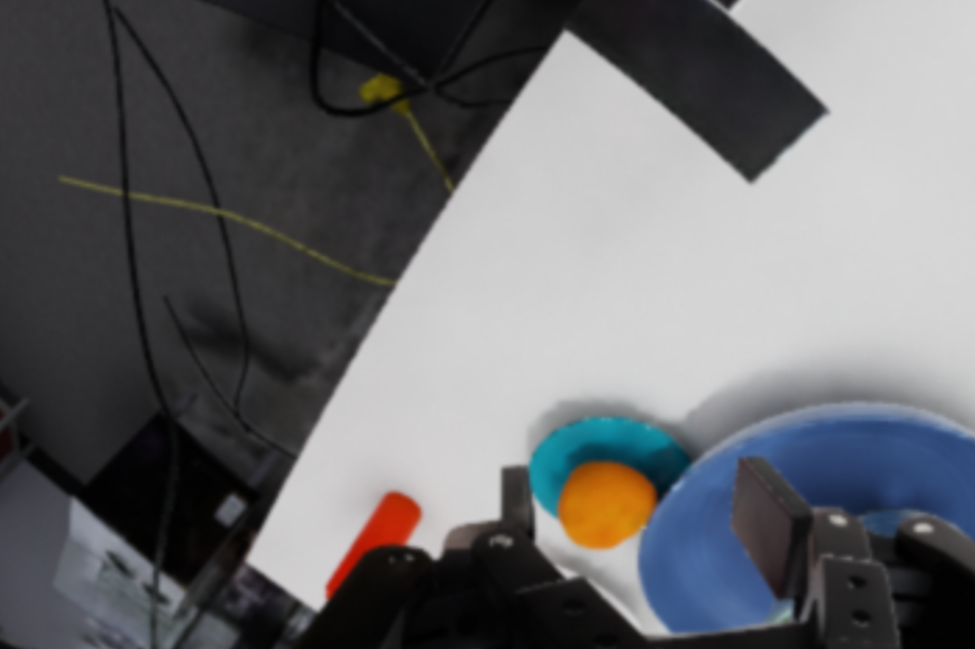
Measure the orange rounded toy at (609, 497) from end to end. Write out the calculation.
True span ≈ 5.2 cm
Edges: (584, 548), (625, 465)
Apparent span = sqrt((625 - 584)^2 + (548 - 465)^2) = 93 px
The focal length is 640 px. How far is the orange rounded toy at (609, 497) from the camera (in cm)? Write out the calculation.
Depth = focal length * true span / apparent span = 640 * 5.2 / 93 = 35.8 cm
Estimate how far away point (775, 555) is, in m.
0.133
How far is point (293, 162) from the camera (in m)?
1.200
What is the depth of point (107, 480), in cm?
149.6
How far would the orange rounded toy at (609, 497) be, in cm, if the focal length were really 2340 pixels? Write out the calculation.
Depth = focal length * true span / apparent span = 2340 * 5.2 / 93 = 130.8 cm
